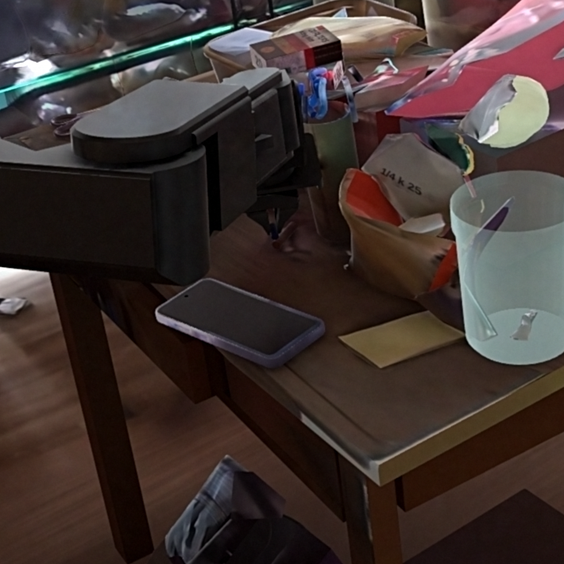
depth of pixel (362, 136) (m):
1.38
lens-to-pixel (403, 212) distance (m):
1.29
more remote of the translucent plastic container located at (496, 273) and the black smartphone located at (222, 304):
black smartphone
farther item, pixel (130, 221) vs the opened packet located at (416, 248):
opened packet located at (416, 248)
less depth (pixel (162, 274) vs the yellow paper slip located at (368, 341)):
pixel (162, 274)
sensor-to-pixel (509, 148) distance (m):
1.24
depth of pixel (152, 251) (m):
0.84
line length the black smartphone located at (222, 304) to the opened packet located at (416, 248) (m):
0.21
